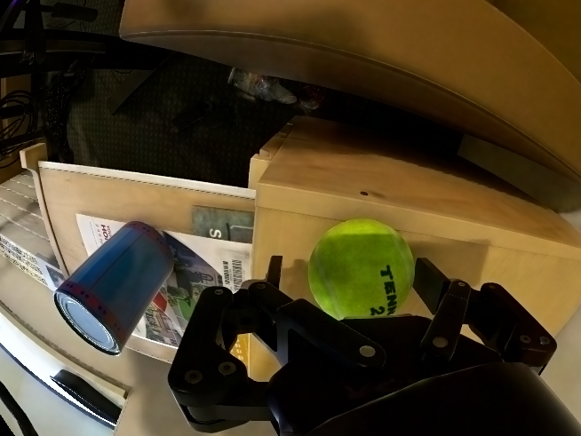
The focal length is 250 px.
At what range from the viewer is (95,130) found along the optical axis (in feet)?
2.909

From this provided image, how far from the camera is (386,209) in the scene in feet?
0.533

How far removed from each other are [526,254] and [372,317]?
0.715 feet

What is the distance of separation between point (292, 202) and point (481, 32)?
0.212m

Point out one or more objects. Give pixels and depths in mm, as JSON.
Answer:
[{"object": "blue tin", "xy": [127, 257], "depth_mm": 185}, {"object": "grey-green document", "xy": [240, 227], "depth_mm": 221}, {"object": "tennis ball", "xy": [345, 271], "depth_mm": 124}]

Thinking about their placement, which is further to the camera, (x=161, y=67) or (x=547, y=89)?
(x=161, y=67)

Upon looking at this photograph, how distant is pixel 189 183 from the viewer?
21.0 centimetres

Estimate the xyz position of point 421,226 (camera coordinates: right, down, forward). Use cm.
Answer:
(9.4, 0.7, 16.6)

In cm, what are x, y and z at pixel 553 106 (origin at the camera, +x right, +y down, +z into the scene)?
(26.0, -11.4, 13.6)

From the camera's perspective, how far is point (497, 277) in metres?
0.188

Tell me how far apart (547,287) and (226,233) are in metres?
0.388

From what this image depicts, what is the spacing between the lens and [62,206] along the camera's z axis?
23.6 cm

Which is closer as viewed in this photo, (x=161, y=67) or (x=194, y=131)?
(x=161, y=67)

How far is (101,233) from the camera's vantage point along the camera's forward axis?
0.242m

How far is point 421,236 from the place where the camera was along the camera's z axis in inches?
6.87

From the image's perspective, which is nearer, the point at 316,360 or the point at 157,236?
the point at 316,360

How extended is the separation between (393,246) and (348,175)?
98 mm

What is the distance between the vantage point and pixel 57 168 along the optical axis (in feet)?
0.697
